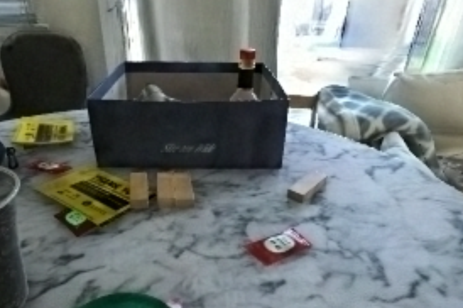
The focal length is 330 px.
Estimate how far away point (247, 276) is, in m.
0.349
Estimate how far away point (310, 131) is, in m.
0.697
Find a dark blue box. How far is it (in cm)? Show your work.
Location: (200, 126)
Opposite edges: (87, 115), (286, 115)
Size in pixels = 286 - 87 = 199 px
Physical size ≈ 30.2 cm
Distance from the camera = focal length · physical size / size in pixels = 330 · 30.2 / 199 = 50.1 cm
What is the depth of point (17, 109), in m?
1.698
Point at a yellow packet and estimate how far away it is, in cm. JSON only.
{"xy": [105, 198], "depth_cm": 46.5}
